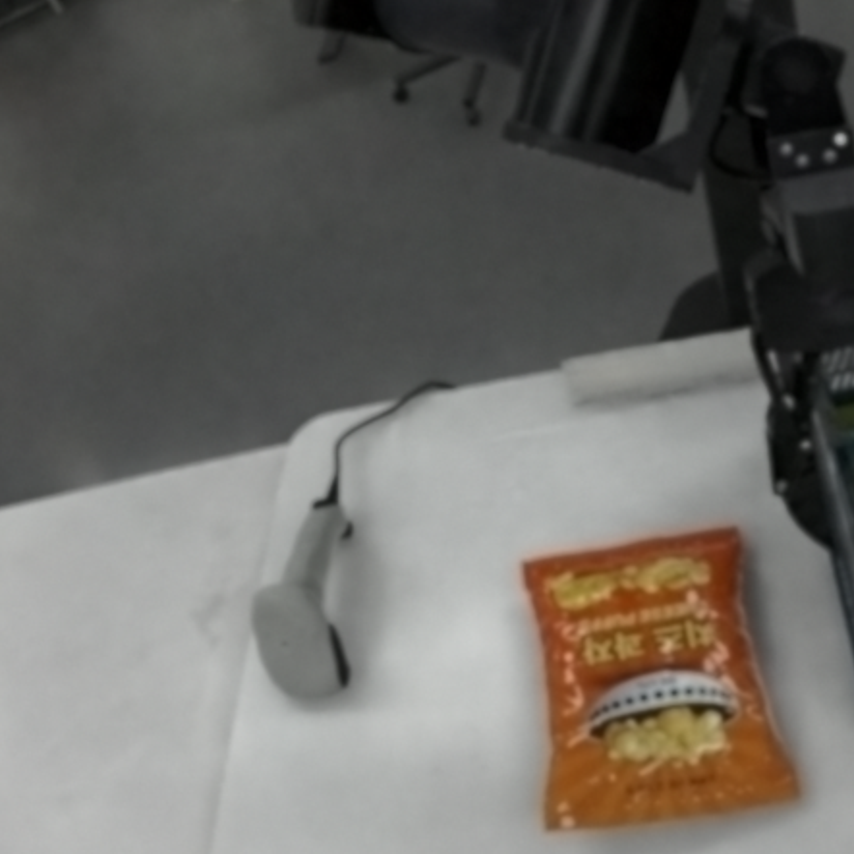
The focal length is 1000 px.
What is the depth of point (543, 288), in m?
2.170
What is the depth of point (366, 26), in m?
0.580
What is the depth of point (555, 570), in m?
0.737
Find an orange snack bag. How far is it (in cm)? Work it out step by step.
Location: (655, 731)
Edges: (544, 695), (755, 666)
Size in the image = sqrt((755 - 544)^2 + (695 - 666)^2) = 213 px
True size ≈ 14.3 cm
Depth = focal length * true size / size in the image = 1000 * 14.3 / 213 = 67.1 cm
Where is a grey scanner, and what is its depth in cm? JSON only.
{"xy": [288, 611], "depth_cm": 73.0}
